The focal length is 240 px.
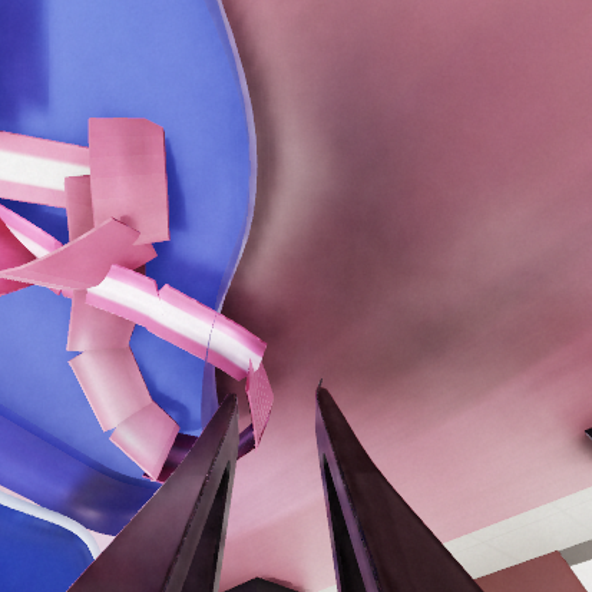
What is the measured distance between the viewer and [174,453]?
12.9cm

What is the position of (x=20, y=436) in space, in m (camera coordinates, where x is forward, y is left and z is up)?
(0.128, 0.148, -0.070)

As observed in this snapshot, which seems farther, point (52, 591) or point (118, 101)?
point (52, 591)

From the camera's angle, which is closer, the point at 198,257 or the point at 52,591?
the point at 198,257

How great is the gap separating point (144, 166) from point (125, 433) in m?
0.115

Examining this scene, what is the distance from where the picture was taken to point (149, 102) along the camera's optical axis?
0.063 metres

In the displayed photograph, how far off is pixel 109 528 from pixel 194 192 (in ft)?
0.621

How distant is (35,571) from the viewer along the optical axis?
119 mm

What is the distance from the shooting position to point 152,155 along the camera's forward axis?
0.066 meters

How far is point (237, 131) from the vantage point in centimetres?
6.9

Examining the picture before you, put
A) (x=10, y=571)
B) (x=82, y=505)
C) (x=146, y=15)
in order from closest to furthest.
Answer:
(x=146, y=15)
(x=10, y=571)
(x=82, y=505)

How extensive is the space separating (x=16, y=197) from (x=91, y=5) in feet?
0.194

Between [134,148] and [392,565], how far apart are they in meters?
0.109

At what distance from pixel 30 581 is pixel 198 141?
200 mm

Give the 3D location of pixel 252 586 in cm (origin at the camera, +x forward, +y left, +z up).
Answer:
(24.9, 4.4, -25.0)

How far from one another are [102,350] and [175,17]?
120mm

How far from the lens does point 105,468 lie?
15.5 centimetres

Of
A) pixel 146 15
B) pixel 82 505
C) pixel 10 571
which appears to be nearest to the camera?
pixel 146 15

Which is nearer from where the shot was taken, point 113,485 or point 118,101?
point 118,101

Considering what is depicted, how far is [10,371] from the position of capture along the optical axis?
11.3 cm

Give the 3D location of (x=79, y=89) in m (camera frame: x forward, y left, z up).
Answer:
(0.060, 0.065, 0.062)

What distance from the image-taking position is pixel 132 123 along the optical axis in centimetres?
6.4

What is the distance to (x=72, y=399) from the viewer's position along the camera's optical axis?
0.124 meters
